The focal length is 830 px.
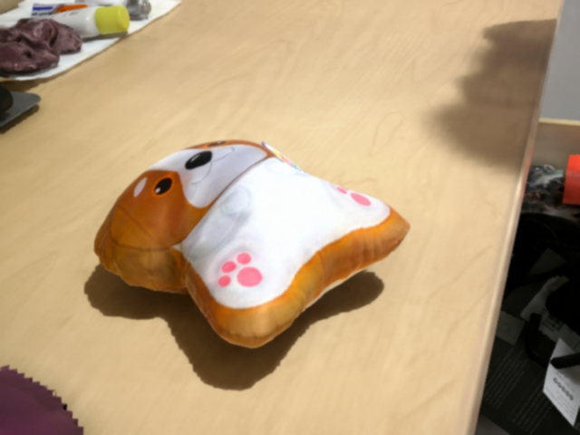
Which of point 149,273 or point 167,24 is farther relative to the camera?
point 167,24

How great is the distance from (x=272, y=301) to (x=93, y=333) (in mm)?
96

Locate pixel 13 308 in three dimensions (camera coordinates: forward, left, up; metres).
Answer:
(0.388, 0.129, -0.042)

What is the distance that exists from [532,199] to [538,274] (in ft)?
0.790

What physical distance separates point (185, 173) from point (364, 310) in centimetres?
10.1

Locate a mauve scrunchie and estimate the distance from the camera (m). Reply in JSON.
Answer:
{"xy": [23, 46], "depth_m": 0.686}

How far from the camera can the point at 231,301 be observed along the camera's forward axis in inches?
12.53

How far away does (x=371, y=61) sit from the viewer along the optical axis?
0.674 m

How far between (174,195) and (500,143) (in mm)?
243

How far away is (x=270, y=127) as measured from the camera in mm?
563

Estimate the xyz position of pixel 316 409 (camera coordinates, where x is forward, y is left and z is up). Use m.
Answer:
(0.316, -0.010, -0.073)

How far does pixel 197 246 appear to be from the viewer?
34.4 cm

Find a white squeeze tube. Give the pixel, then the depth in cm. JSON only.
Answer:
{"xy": [91, 21], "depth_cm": 75.0}

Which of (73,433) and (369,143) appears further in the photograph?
(369,143)

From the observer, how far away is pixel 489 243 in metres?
0.416

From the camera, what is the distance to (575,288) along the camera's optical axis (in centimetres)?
55.8

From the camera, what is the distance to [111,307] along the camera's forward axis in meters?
0.384

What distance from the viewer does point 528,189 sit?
0.839m

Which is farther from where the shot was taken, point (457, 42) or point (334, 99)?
point (457, 42)
